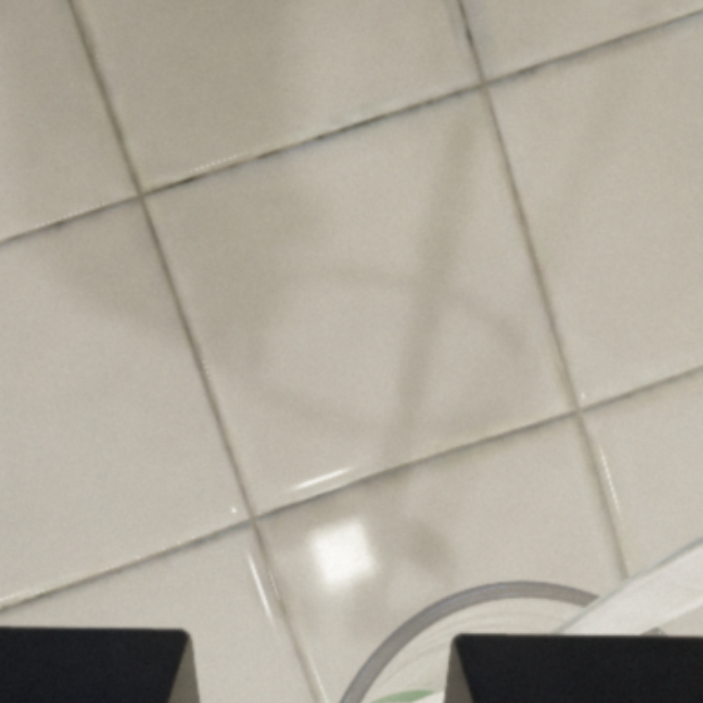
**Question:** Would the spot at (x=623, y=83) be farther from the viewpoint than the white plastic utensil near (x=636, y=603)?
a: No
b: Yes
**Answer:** b

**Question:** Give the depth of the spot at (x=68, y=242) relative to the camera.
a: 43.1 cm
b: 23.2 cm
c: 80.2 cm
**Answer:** b

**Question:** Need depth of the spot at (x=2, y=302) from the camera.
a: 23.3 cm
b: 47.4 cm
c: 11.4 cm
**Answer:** a

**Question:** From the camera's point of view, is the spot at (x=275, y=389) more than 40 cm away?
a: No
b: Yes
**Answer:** a

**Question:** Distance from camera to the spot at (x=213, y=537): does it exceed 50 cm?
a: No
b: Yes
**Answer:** a

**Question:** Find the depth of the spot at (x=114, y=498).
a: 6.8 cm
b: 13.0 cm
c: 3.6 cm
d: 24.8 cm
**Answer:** d

